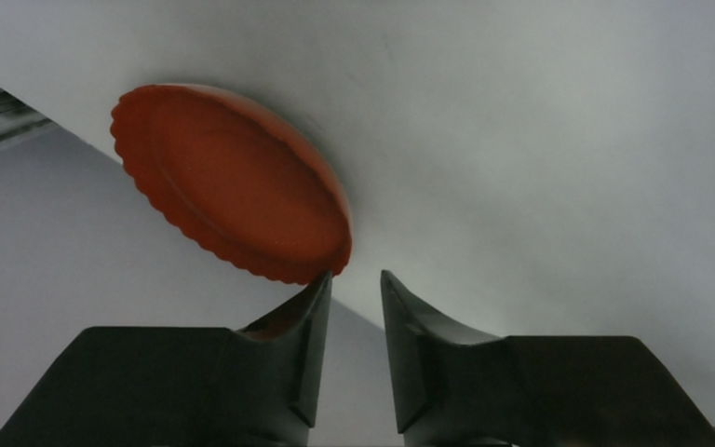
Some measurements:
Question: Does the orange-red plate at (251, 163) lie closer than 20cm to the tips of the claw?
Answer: yes

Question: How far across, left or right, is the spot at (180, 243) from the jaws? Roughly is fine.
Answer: 21cm to the left, approximately.

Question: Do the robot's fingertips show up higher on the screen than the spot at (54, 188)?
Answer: No.

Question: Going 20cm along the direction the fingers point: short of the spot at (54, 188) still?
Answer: no

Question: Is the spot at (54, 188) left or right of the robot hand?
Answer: From what I can see, left.

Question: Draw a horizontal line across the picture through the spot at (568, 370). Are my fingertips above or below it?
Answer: In the picture, the fingertips are above the spot at (568, 370).

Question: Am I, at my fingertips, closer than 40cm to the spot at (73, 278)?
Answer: yes

